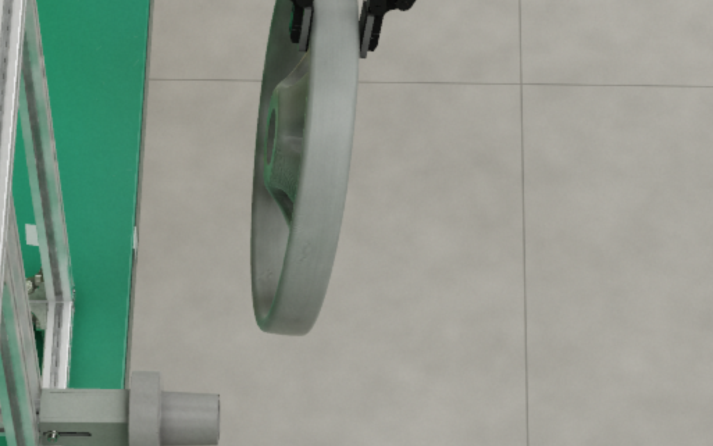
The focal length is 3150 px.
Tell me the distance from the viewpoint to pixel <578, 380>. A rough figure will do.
Roughly 342 cm.

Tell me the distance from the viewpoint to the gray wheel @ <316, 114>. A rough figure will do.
Roughly 223 cm.

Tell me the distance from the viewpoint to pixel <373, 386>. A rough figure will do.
Roughly 341 cm.

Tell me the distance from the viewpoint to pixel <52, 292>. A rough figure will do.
Roughly 246 cm.

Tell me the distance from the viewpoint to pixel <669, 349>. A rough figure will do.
Roughly 344 cm.

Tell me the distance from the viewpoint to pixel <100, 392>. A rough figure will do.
Roughly 222 cm.

